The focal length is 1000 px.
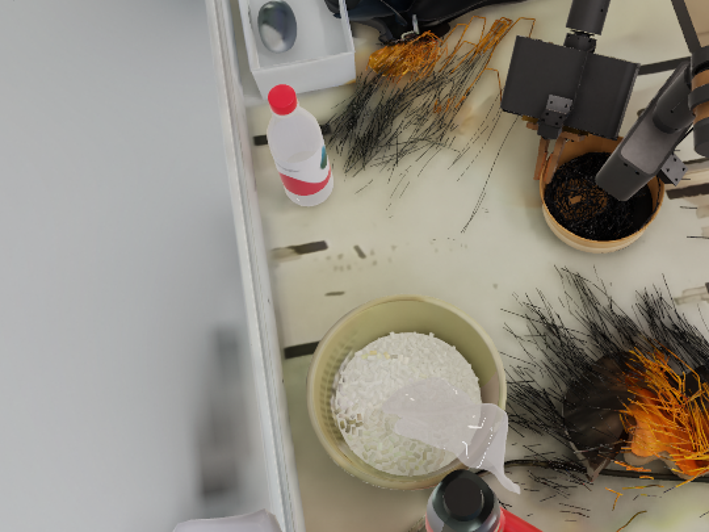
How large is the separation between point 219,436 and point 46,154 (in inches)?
14.55

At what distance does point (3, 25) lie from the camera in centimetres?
114.0

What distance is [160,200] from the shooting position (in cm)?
103.4

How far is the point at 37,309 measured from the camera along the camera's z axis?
100.1 cm

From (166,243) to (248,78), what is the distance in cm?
40.9

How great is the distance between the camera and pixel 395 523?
110.9cm

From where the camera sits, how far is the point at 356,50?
134.8 centimetres

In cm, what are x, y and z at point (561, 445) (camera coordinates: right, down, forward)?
(23.0, 20.0, 112.3)

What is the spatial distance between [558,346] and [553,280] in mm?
82

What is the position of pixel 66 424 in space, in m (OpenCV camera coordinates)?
(-0.273, 0.150, 0.952)

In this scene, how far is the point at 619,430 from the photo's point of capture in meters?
1.09

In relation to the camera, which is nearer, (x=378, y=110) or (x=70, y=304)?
(x=70, y=304)

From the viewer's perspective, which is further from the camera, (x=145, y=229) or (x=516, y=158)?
(x=516, y=158)

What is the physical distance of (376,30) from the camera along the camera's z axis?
135.7 centimetres

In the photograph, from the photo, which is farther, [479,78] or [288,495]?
[479,78]

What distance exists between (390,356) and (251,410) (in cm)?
24.8

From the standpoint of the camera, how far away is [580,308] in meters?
1.18
